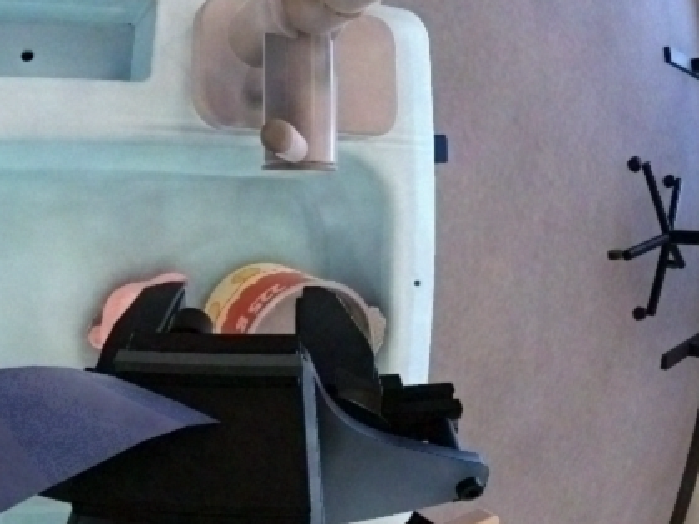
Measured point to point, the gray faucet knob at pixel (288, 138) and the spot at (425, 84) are 6 inches apart.
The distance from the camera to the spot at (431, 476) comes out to 4 inches.
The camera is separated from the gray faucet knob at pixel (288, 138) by 5 inches.
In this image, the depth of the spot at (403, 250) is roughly 10 inches.
